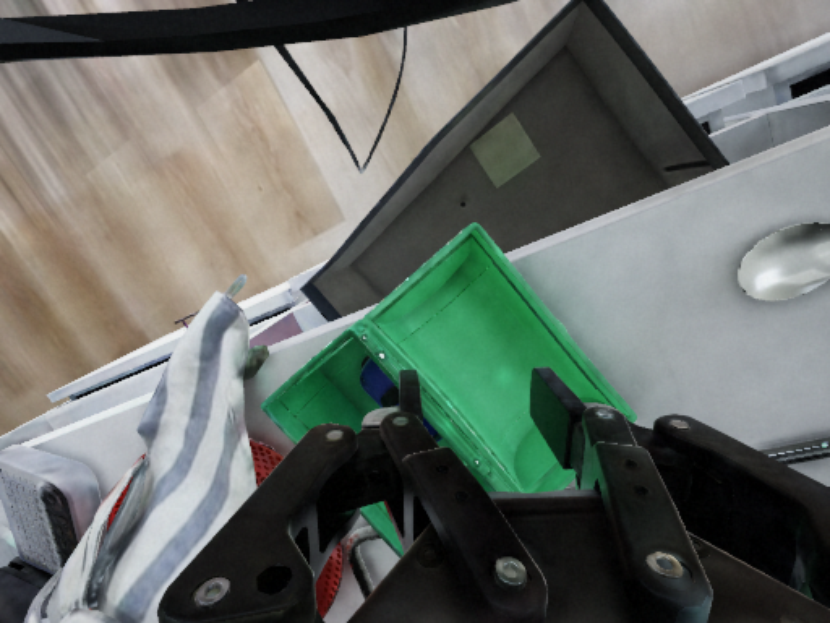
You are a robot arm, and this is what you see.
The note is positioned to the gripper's right.
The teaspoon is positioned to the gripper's right.
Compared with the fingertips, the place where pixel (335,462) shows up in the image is lower.
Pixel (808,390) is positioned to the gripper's right.
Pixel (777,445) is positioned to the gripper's right.
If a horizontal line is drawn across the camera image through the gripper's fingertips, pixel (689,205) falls above it.
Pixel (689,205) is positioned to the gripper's right.
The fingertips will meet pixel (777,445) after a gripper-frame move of 19cm right, 6cm down and 5cm forward.
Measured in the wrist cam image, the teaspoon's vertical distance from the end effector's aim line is 5cm up.
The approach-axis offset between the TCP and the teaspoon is 4cm.
